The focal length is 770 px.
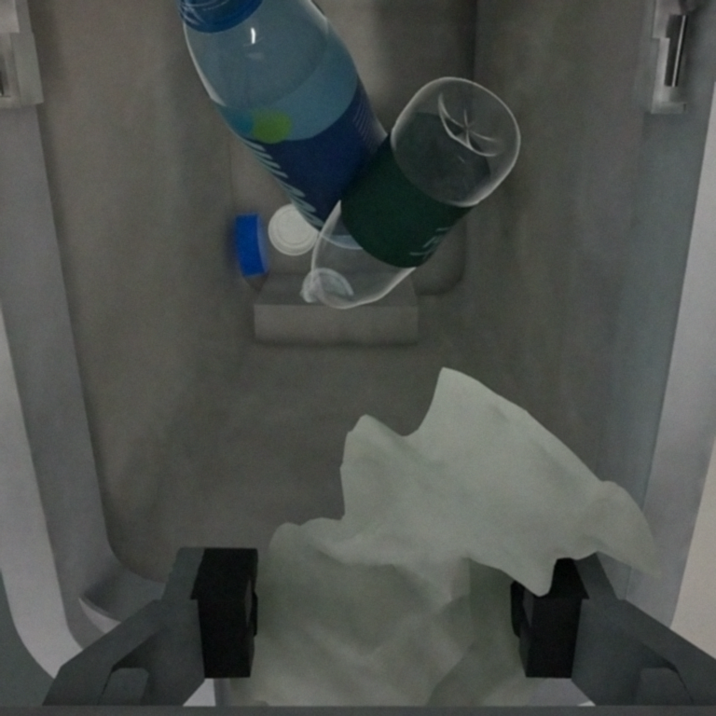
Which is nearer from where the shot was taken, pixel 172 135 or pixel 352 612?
pixel 352 612

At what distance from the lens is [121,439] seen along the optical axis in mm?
284

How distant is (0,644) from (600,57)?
174.0 cm

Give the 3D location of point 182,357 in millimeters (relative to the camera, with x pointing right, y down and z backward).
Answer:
(-85, 0, -373)

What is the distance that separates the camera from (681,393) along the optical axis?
186 millimetres

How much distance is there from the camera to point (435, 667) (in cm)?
14.9

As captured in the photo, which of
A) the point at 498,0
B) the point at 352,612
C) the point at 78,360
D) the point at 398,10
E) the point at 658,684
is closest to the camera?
the point at 658,684

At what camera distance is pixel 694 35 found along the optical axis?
16.7 cm

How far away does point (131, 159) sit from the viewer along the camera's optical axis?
0.968ft

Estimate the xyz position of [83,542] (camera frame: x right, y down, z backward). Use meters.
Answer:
(-0.080, 0.054, -0.226)

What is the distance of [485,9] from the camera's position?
43.7 cm

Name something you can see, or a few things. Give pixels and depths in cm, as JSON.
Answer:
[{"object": "blue bottle cap", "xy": [253, 229], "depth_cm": 48.0}, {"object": "clear plastic bottle", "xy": [458, 144], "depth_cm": 32.5}]

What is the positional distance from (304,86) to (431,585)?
0.261 m

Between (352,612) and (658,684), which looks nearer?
(658,684)

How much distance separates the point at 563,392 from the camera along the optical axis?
0.295m

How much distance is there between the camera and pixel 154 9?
12.79 inches

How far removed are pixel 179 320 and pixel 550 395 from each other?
175 mm
